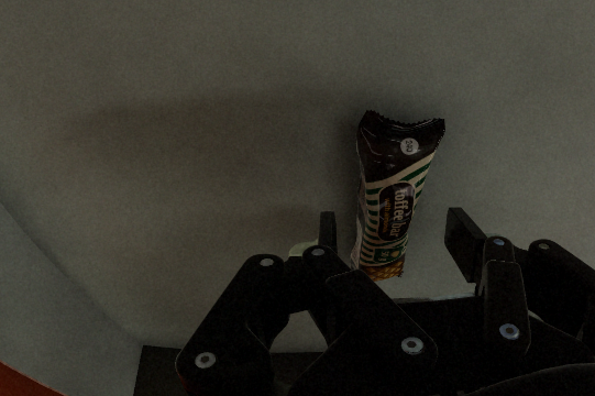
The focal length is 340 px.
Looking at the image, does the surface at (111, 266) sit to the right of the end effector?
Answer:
No
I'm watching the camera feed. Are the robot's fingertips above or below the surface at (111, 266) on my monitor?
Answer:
Above
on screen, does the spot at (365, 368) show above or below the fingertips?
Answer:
Below
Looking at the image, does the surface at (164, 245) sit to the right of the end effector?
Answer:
No
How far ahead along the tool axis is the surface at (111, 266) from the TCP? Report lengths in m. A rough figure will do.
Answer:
0.05
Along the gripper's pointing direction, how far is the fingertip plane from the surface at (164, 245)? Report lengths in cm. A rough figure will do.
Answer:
4
